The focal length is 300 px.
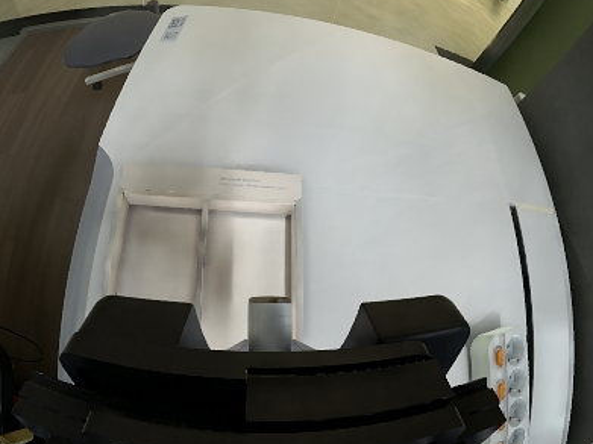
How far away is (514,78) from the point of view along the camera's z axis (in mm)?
1244

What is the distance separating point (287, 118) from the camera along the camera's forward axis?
1.159ft

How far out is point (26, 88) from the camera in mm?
996

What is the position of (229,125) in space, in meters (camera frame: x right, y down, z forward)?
(-0.079, -0.115, 0.333)

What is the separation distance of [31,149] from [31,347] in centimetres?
85.1

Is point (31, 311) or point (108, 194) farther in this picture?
point (31, 311)

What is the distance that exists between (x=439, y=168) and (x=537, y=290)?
0.859ft

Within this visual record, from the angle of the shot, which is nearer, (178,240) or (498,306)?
(178,240)

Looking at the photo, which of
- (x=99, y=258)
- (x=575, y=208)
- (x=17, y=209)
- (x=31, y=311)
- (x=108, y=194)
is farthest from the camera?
(x=17, y=209)

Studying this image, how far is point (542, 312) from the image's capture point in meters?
0.346

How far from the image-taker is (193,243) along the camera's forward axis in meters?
0.277

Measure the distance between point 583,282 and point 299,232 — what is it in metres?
0.547

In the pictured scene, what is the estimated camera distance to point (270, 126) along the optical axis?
34.4 centimetres

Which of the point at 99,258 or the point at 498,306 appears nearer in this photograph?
the point at 99,258

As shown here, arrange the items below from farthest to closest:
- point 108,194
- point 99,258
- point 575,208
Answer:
point 575,208 > point 108,194 > point 99,258

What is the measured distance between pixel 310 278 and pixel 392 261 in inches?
3.81

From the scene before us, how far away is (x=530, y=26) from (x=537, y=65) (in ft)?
0.851

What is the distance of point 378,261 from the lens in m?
0.316

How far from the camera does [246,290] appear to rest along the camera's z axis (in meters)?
0.275

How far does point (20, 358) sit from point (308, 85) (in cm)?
127.4

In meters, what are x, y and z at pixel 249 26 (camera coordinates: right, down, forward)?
(-0.074, -0.317, 0.406)

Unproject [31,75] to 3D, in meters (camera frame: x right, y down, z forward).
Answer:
(-1.472, -0.782, 1.025)

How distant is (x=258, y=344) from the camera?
140 millimetres
